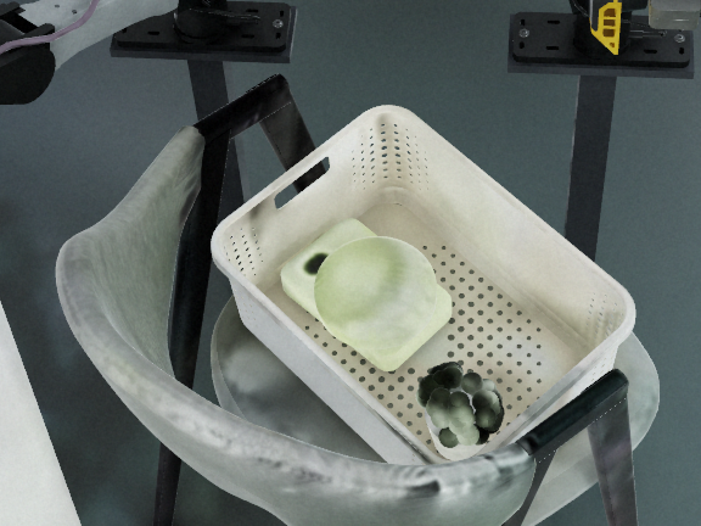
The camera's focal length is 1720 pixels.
Input: From where this photo was taken, how far away is the point at x=321, y=453?
Options: 2 ft | 5 ft
Output: 5 ft
Input: distance camera the small plant near x=464, y=417
Options: 11 ft | 25 ft | 54 ft | 5 ft
Output: 5 ft
Input: What's the z-distance of the point at x=632, y=374 from the camera?
Options: 6 ft | 8 ft
Output: 6 ft
